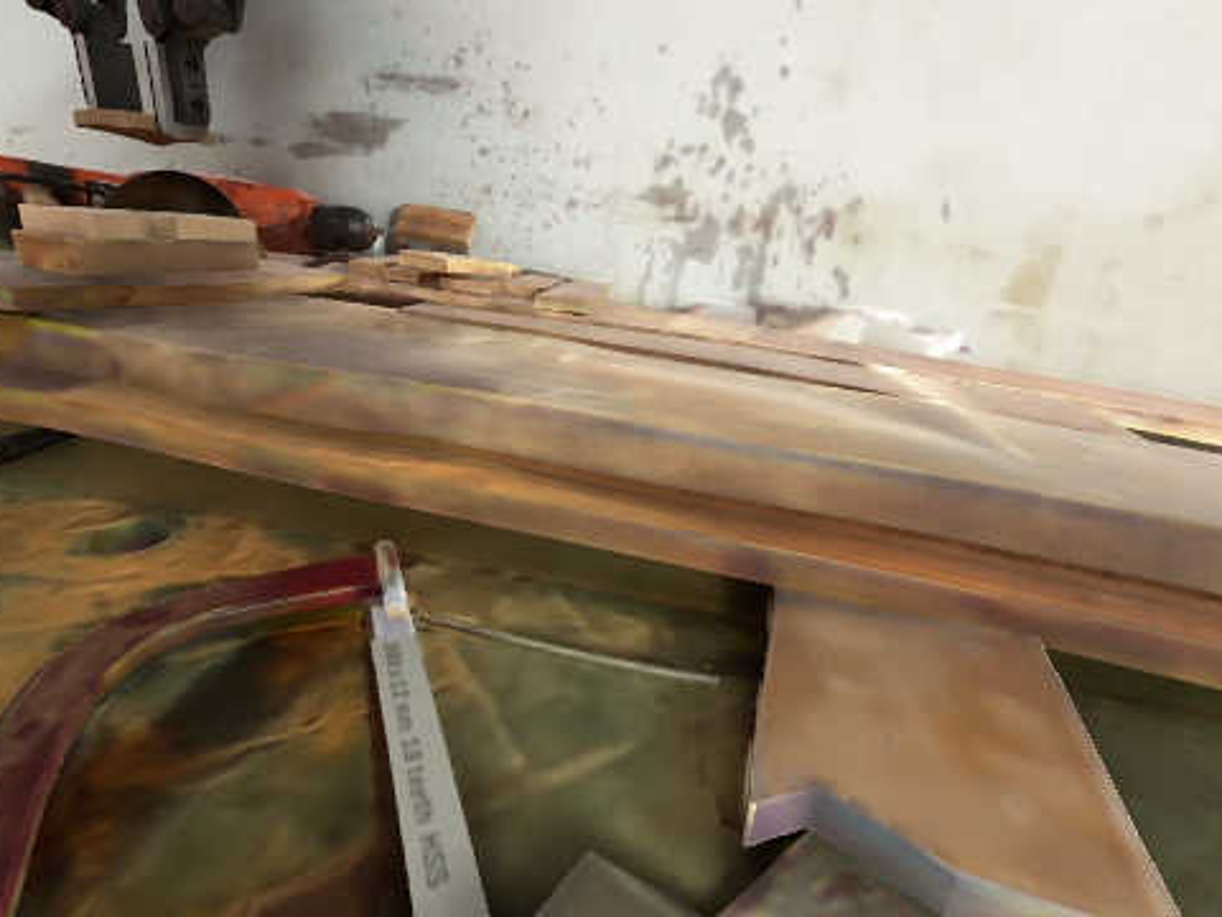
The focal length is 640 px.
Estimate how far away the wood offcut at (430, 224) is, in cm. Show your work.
True span ≈ 7.4 cm
Endpoints: (397, 219), (475, 232)
Span in the image = √((475 - 397)² + (232 - 219)²) = 79 px
Depth = focal length · true span / span in the image = 640 · 7.4 / 79 = 59.9 cm
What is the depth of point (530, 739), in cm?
17.1
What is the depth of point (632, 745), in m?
0.172
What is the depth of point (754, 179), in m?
0.514
